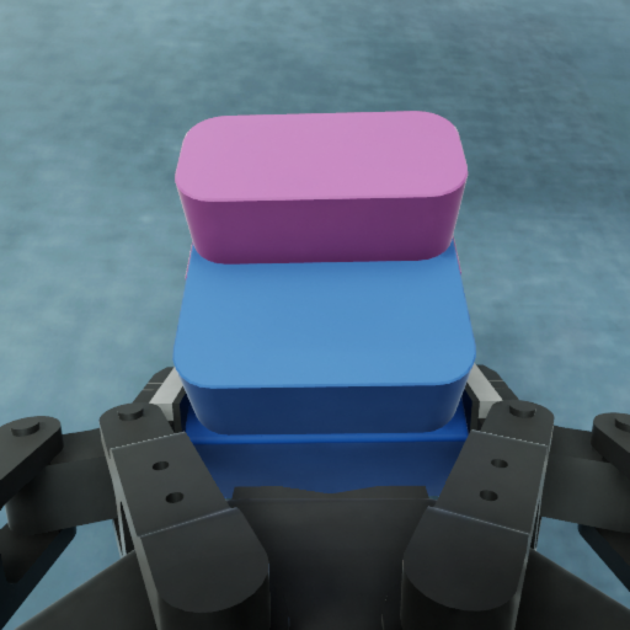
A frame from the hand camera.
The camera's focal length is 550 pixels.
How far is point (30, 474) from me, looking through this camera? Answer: 96mm
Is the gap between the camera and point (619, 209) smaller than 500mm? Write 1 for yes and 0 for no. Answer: 1
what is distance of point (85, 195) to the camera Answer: 246mm
